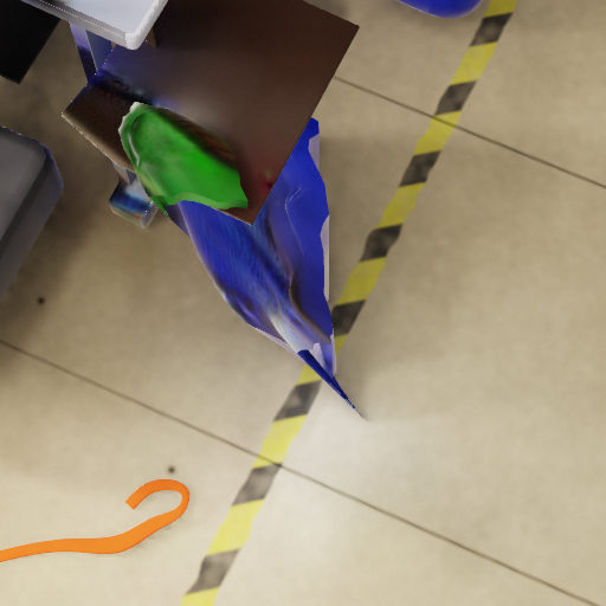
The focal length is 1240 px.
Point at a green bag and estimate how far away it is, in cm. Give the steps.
Pixel: (180, 169)
Endpoints: (135, 171), (228, 144)
Size in the image = √((228 - 135)² + (171 - 144)²) = 97 px
Real size ≈ 14.3 cm
Depth = focal length · real size / size in the image = 1240 · 14.3 / 97 = 182.8 cm
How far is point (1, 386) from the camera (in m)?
2.398
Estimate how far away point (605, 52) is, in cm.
264.8
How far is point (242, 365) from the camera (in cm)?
242.1
